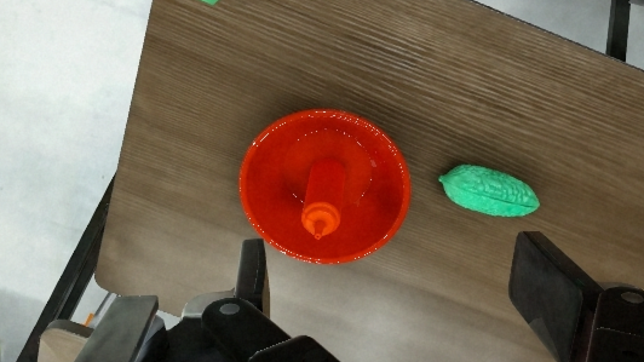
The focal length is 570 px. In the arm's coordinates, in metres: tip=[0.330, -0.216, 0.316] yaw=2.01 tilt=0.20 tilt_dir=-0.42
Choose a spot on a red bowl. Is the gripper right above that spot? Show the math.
Red bowl: pixel (368, 195)
Going straight down, the gripper lands at: (382, 21)
Offset right in the image ~ -0.004 m
Offset up in the image ~ -0.167 m
Image right, in the arm's axes = (cos(yaw), sin(yaw)) = (cos(2.01), sin(2.01)) = (-0.425, 0.905)
Image up, in the arm's axes = (-sin(yaw), cos(yaw)) = (-0.905, -0.425)
Move = offset right * image right + offset up * image up = -0.004 * (-0.425, 0.905) + (-0.167) * (-0.905, -0.425) = (0.153, 0.067) m
Target = tip + move = (0.330, -0.216) + (0.153, 0.067) = (0.483, -0.149) m
Distance to move = sqrt(0.153**2 + 0.067**2) = 0.167 m
Lined up (within 0.02 m)? 0.167 >= 0.02, so no
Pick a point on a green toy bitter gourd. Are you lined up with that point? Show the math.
Green toy bitter gourd: pixel (513, 196)
Going straight down, the gripper lands at: (382, 21)
Offset right in the image ~ 0.128 m
Offset up in the image ~ -0.147 m
Image right, in the arm's axes = (cos(yaw), sin(yaw)) = (cos(2.01), sin(2.01)) = (-0.425, 0.905)
Image up, in the arm's axes = (-sin(yaw), cos(yaw)) = (-0.905, -0.425)
Move = offset right * image right + offset up * image up = 0.128 * (-0.425, 0.905) + (-0.147) * (-0.905, -0.425) = (0.079, 0.178) m
Target = tip + move = (0.330, -0.216) + (0.079, 0.178) = (0.409, -0.038) m
Distance to move = sqrt(0.079**2 + 0.178**2) = 0.195 m
Lined up (within 0.02 m)? 0.195 >= 0.02, so no
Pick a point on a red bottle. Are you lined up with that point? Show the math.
Red bottle: pixel (318, 216)
Going straight down, the gripper lands at: (382, 21)
Offset right in the image ~ -0.046 m
Offset up in the image ~ -0.143 m
Image right, in the arm's axes = (cos(yaw), sin(yaw)) = (cos(2.01), sin(2.01)) = (-0.425, 0.905)
Image up, in the arm's axes = (-sin(yaw), cos(yaw)) = (-0.905, -0.425)
Move = offset right * image right + offset up * image up = -0.046 * (-0.425, 0.905) + (-0.143) * (-0.905, -0.425) = (0.149, 0.019) m
Target = tip + move = (0.330, -0.216) + (0.149, 0.019) = (0.479, -0.197) m
Distance to move = sqrt(0.149**2 + 0.019**2) = 0.150 m
Lined up (within 0.02 m)? 0.150 >= 0.02, so no
